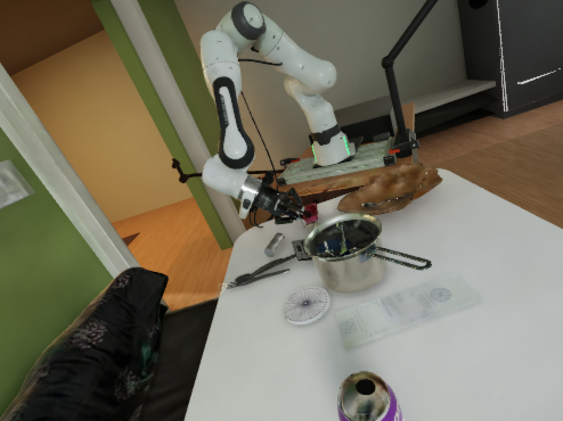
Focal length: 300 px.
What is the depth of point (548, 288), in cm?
49.0
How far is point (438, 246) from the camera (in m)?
0.674
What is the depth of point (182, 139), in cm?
243.2
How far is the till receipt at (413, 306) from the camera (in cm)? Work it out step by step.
Physical size ~ 24.5 cm
Edge pixels: (340, 331), (470, 287)
Size in pixels = sqrt((470 - 340)**2 + (331 - 287)**2) = 137 px
Distance = focal length * physical size / size in pixels = 300 * 24.5 / 137 = 53.6 cm
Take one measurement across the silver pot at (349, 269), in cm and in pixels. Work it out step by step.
Physical size ~ 17.3 cm
Edge pixels: (353, 213), (377, 283)
Size in pixels = sqrt((377 - 353)**2 + (283 - 213)**2) = 74 px
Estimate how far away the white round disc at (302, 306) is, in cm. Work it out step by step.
Physical size ~ 10.0 cm
Edge pixels: (285, 316), (328, 294)
Size in pixels = sqrt((328 - 285)**2 + (316 - 294)**2) = 48 px
Distance = focal length * physical size / size in pixels = 300 * 10.0 / 48 = 62.5 cm
